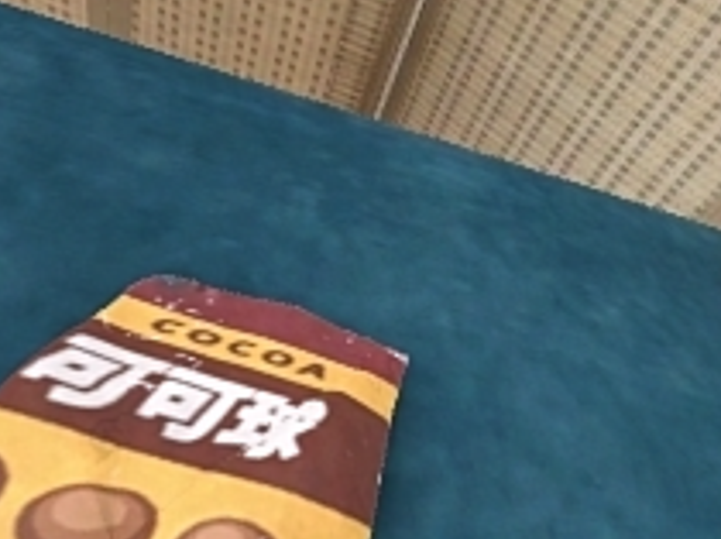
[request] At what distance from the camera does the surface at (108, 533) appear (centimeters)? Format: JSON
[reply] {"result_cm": 9.2}
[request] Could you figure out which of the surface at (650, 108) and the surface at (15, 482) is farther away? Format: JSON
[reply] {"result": "surface at (650, 108)"}
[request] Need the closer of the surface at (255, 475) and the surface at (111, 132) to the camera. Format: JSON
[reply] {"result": "surface at (255, 475)"}
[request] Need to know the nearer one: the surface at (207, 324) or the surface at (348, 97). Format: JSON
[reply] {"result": "surface at (207, 324)"}
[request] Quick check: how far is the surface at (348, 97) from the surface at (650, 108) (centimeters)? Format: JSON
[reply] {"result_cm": 42.8}
